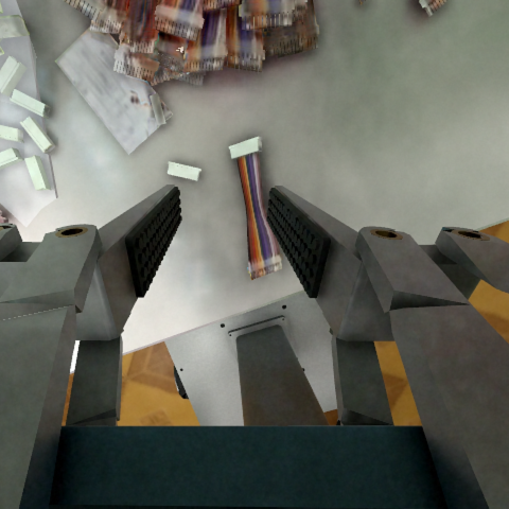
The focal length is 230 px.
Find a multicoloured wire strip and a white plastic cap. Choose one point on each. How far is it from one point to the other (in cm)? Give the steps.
Multicoloured wire strip: at (259, 226), depth ≈ 16.0 cm
White plastic cap: at (192, 175), depth ≈ 15.3 cm
Difference across the image ≈ 5.7 cm
Depth difference = 16.0 − 15.3 = 0.7 cm
Distance = √(difference across the image² + depth difference²) = √(5.7² + 0.7²) = 5.7 cm
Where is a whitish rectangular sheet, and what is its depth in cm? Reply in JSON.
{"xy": [133, 118], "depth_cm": 14.9}
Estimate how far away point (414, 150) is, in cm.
15.4
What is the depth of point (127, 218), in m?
0.071
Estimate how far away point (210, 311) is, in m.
0.179
